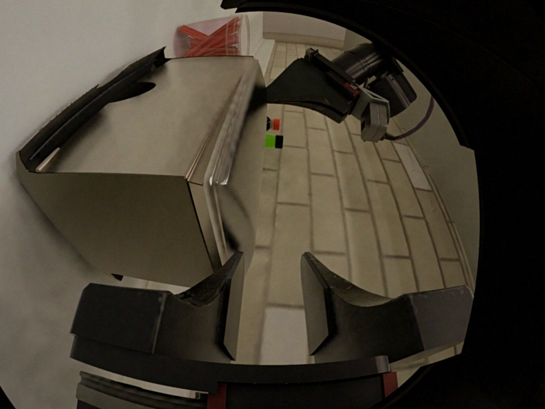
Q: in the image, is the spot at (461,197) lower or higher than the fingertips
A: Higher.
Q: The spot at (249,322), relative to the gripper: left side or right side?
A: Left.
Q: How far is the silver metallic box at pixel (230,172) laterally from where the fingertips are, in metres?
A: 0.02 meters left.
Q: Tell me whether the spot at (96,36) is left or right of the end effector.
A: Left.
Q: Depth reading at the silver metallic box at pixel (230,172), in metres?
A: 0.11 meters.
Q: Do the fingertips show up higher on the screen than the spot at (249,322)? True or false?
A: True.
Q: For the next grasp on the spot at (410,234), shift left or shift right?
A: Right.
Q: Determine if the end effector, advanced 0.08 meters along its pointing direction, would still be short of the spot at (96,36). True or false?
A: True.
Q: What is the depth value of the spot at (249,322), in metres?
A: 0.34 meters.
